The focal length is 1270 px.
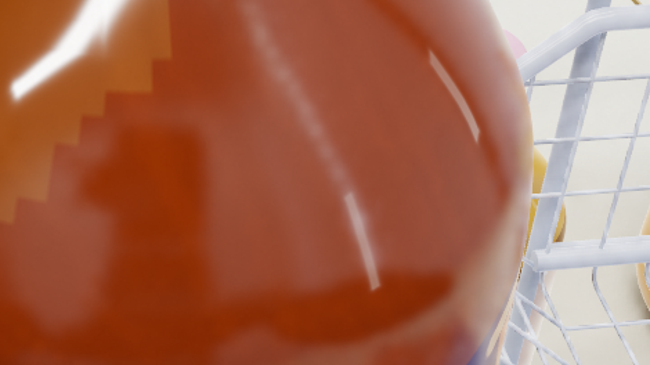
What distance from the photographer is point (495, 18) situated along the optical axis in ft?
0.32

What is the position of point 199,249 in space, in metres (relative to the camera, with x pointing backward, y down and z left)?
(-0.076, 0.004, 0.008)

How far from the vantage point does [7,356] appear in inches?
3.04

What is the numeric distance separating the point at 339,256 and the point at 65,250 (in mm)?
17

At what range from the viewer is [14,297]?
2.99 inches

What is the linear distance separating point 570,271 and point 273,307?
0.41 m

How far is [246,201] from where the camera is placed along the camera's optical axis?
76 millimetres

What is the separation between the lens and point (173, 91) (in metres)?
0.07

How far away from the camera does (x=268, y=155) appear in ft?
0.25

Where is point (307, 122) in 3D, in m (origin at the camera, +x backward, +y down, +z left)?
(-0.078, -0.004, 0.001)

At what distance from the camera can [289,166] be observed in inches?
3.04

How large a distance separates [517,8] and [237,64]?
1.831 ft

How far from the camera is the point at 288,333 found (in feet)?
0.26

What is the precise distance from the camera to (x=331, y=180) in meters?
0.08

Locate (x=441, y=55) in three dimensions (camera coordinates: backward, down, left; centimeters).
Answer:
(-8.6, -0.8, -0.8)
